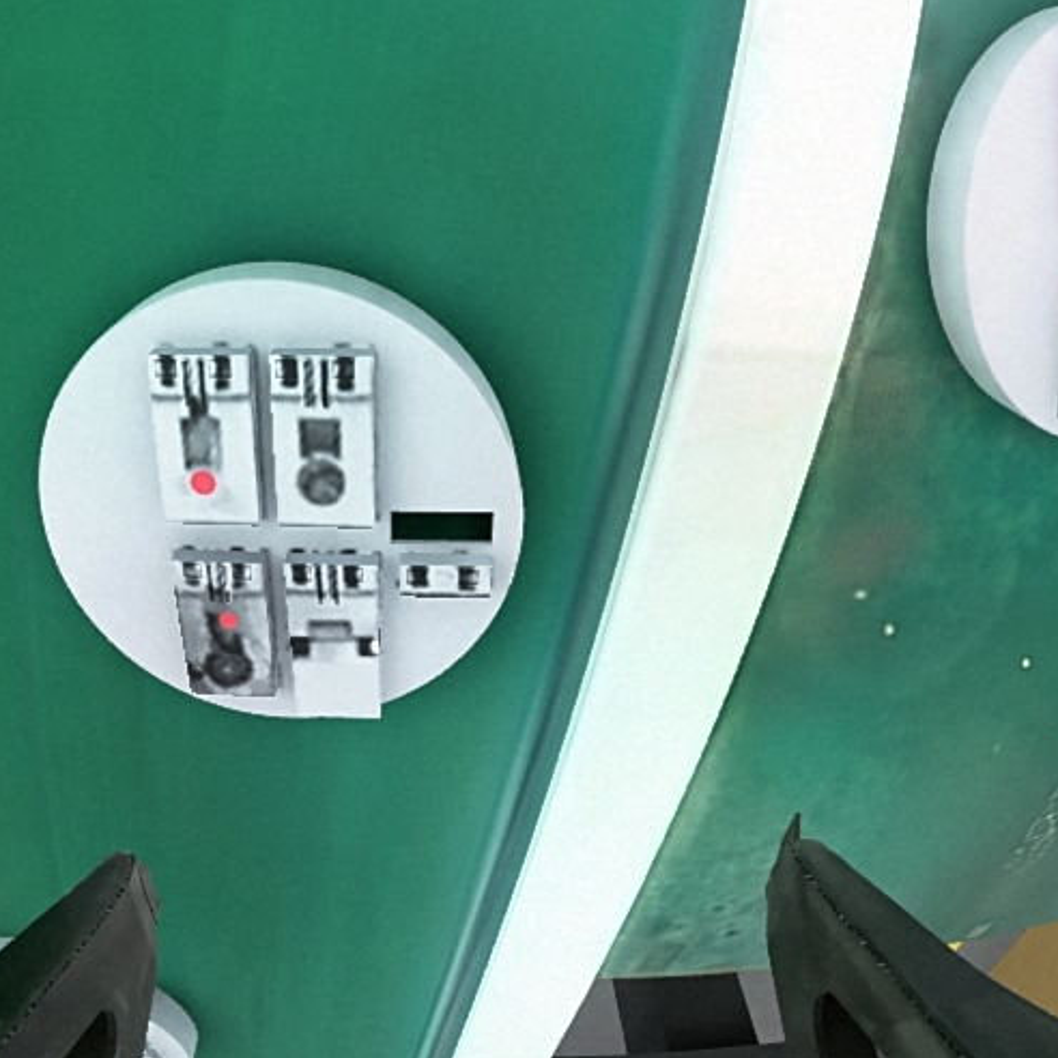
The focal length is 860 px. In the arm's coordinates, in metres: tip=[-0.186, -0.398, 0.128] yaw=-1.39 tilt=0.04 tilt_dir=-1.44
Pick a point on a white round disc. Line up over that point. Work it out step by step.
White round disc: at (312, 435)
Spot straight below the gripper: (442, 496)
Error right in the image: about -0.025 m
Error up in the image: about 0.024 m
Image right, in the arm's axes = (cos(yaw), sin(yaw)) = (cos(-1.39), sin(-1.39)) = (0.180, -0.984)
Image up, in the arm's axes = (-sin(yaw), cos(yaw)) = (0.984, 0.180)
Move = error right * image right + error up * image up = -0.025 * (0.180, -0.984) + 0.024 * (0.984, 0.180) = (0.019, 0.029) m
Goal = tip + move = (-0.186, -0.398) + (0.019, 0.029) = (-0.167, -0.369) m
Distance to move = sqrt(0.019^2 + 0.029^2) = 0.035 m
Lined up before moving (within 0.02 m)? 0.035 >= 0.02, so no
